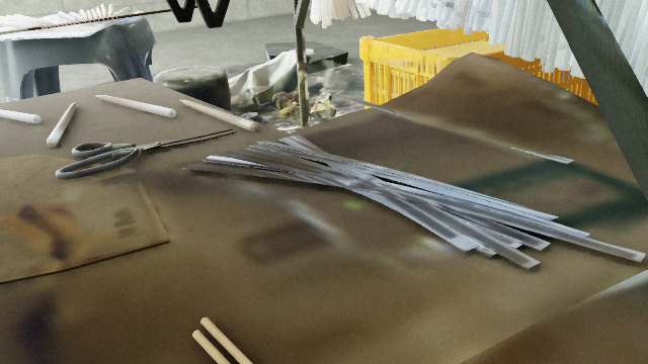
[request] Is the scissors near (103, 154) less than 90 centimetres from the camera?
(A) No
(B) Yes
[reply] B
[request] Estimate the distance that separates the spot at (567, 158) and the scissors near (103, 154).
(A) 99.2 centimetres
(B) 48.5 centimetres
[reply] B
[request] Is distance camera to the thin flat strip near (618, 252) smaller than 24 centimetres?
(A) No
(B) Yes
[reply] A
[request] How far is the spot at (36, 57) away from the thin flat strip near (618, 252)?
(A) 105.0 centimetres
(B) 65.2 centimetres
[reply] A
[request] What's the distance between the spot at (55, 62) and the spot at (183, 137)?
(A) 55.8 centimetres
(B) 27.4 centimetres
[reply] A
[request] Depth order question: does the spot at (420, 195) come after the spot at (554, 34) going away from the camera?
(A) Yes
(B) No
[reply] B
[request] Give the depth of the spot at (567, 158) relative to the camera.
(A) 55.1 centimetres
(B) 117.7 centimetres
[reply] A
